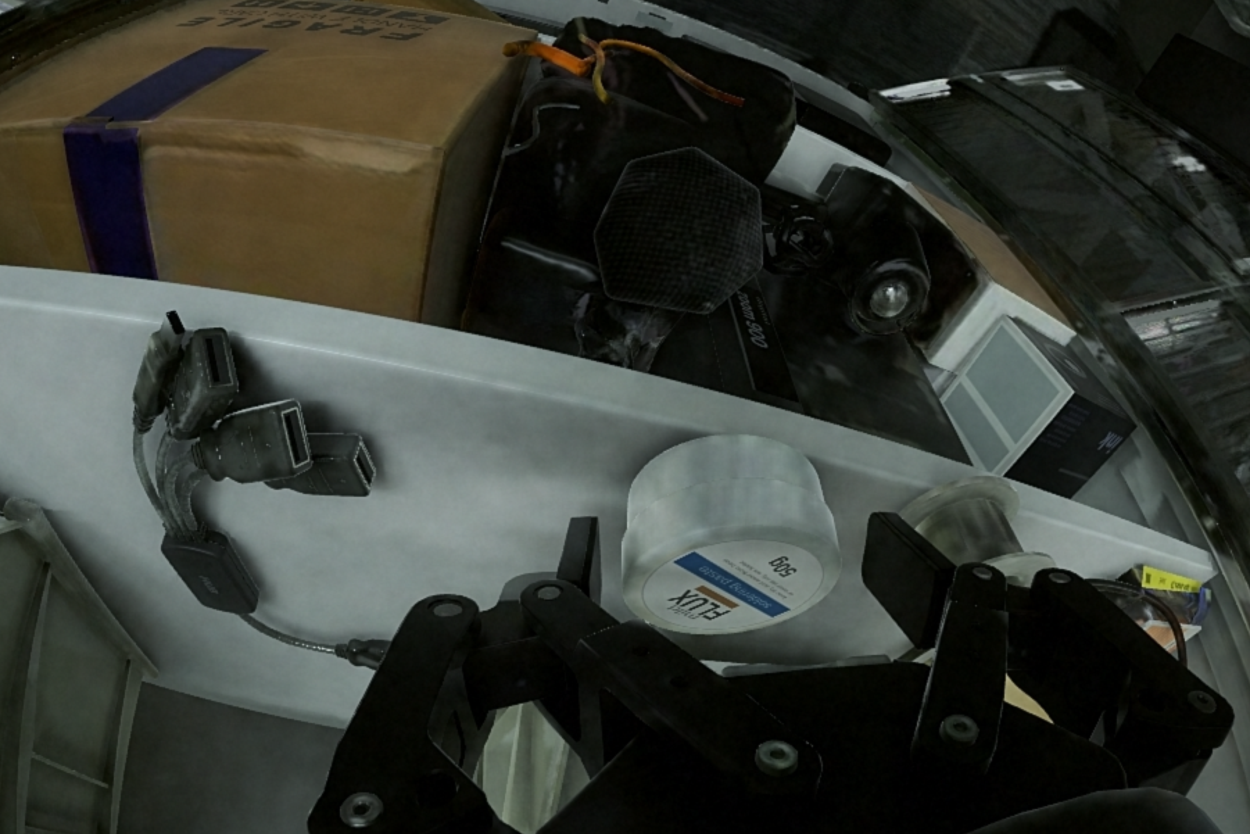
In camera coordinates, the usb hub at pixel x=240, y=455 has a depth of 116 millimeters.
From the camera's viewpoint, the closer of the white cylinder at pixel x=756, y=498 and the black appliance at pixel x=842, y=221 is the white cylinder.
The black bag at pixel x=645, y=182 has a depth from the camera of 303 millimeters.
